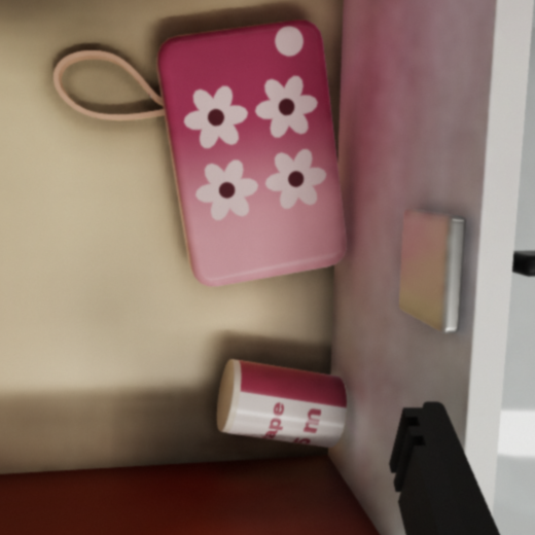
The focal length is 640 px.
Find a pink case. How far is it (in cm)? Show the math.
Pixel: (259, 202)
Endpoints: (184, 35), (220, 285)
Size in pixels = √((220 - 184)² + (285 - 35)²) = 253 px
Real size ≈ 12.7 cm
Distance = focal length · real size / size in pixels = 640 · 12.7 / 253 = 32.1 cm
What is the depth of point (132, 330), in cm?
36.0
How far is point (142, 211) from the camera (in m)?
0.350
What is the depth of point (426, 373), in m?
0.254
